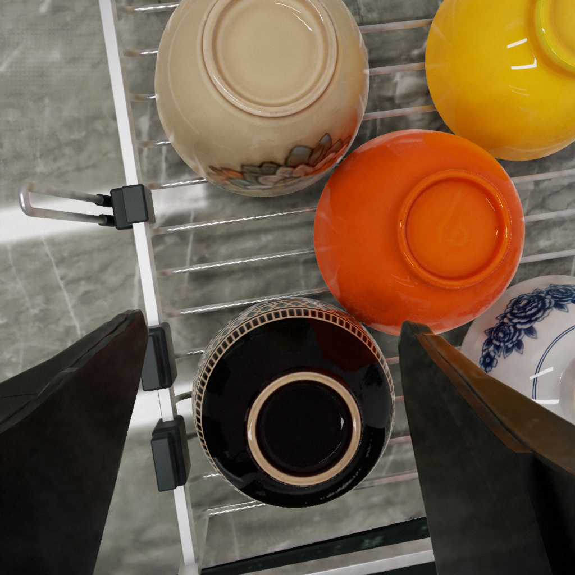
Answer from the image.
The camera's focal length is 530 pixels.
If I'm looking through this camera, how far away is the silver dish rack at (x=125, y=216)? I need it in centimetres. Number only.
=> 26.2
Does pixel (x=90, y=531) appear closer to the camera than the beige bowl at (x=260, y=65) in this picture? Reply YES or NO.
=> YES.
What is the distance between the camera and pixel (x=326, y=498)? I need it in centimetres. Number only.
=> 26.3
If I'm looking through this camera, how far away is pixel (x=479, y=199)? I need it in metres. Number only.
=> 0.250
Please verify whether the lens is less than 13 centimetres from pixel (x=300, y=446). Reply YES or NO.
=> NO.
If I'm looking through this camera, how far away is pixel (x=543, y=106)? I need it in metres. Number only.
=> 0.259
